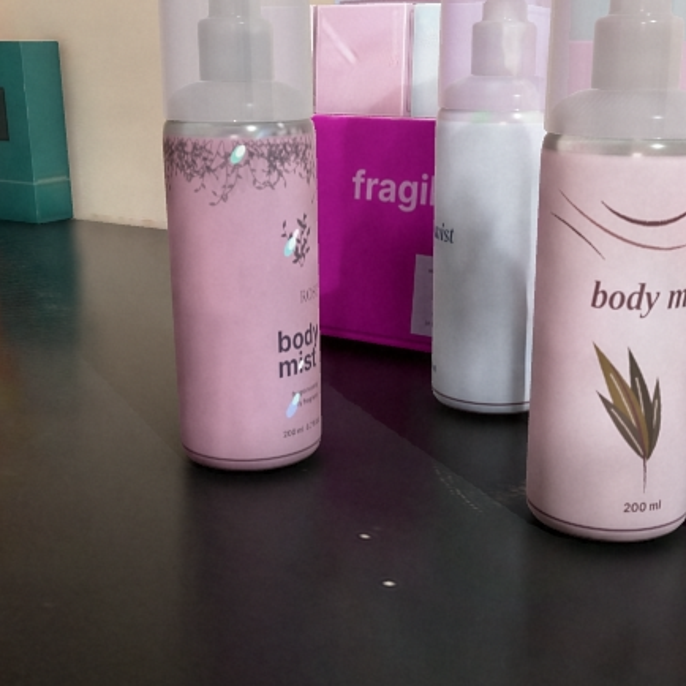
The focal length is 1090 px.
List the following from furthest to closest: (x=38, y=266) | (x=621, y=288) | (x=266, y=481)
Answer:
(x=38, y=266) > (x=266, y=481) > (x=621, y=288)

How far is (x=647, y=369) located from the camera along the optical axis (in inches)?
12.15

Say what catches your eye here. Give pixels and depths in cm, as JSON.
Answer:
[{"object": "pink box", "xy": [373, 67], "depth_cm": 52.3}, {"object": "pink spray bottle", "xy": [236, 367], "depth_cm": 37.3}, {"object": "dark teal box", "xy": [8, 146], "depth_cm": 91.1}]

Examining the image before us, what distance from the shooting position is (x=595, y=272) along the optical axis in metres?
0.305

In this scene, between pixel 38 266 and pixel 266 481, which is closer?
pixel 266 481

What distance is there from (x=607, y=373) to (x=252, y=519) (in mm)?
122

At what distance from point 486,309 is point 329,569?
0.150m

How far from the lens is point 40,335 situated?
0.573 m

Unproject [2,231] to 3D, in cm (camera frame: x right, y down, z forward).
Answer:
(-26.9, -8.7, 88.4)

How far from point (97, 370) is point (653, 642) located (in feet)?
1.028

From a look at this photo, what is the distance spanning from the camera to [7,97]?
0.899m

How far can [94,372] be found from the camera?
0.509 metres

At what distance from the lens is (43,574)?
315mm

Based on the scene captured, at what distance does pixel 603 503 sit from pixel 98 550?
0.499 feet

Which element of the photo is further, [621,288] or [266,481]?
[266,481]

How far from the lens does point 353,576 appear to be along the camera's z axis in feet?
1.020

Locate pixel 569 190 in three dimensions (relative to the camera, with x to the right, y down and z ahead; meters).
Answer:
(0.064, -0.042, 0.305)

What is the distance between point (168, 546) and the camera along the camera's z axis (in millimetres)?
332
